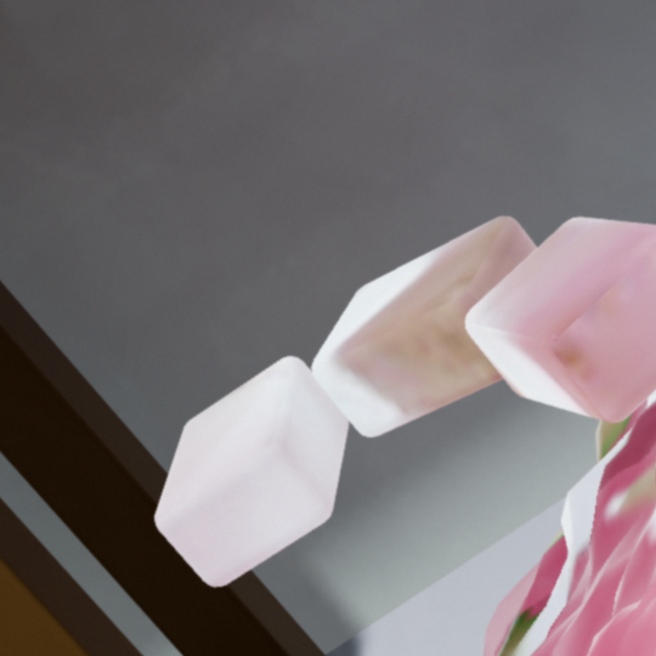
Looking at this photo, what's the depth of the surface at (75,335) in millimeters? Tell me briefly. Close to 1115mm.
Looking at this photo, what's the depth of the surface at (400,141) in millimeters? Tell me briefly. Close to 1074mm.
Looking at this photo, what's the depth of the surface at (275,118) in millimeters? Tell me briefly. Close to 1072mm.
Looking at this photo, what's the depth of the surface at (463,303) in millimeters? Tell me briefly. Close to 502mm.
Looking at this photo, what's the depth of the surface at (554,47) in millimeters? Tell me briefly. Close to 1056mm.
